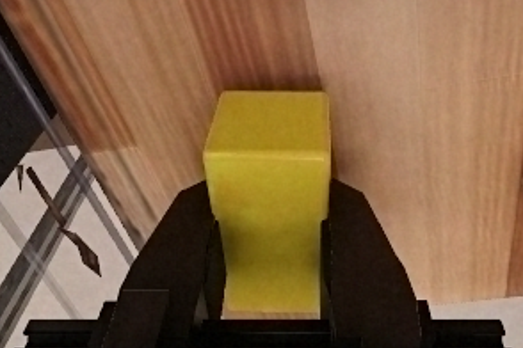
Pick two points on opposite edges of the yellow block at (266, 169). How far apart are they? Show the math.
Physical size: about 6.4 cm
Edge pixels: (266, 90), (266, 312)
Size in the image = 312 - 90 = 222 px
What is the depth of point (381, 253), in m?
0.104
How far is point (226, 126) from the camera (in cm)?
11.1
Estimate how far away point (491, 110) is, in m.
0.141
